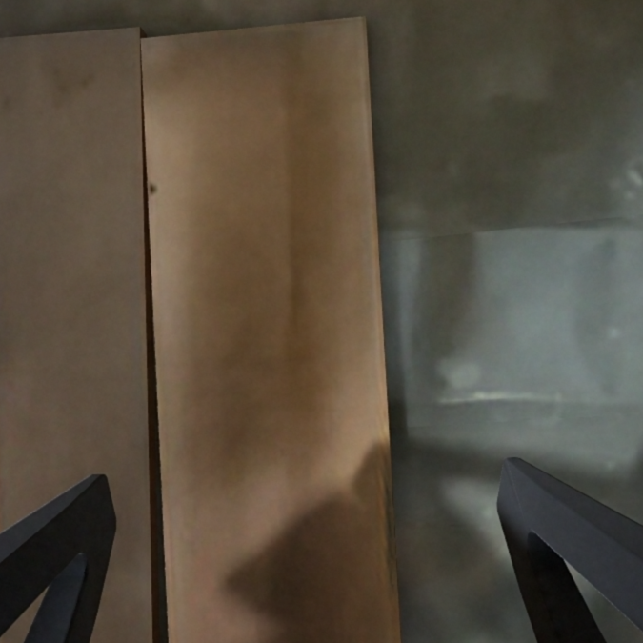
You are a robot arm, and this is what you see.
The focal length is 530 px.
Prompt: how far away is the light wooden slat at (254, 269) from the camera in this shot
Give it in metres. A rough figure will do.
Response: ~0.16 m

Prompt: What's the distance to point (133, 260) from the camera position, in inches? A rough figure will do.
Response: ~6 in

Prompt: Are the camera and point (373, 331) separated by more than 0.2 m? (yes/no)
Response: no

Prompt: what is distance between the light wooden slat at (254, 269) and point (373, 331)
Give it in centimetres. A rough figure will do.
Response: ~4 cm

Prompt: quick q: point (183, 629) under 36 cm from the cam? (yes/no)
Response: yes

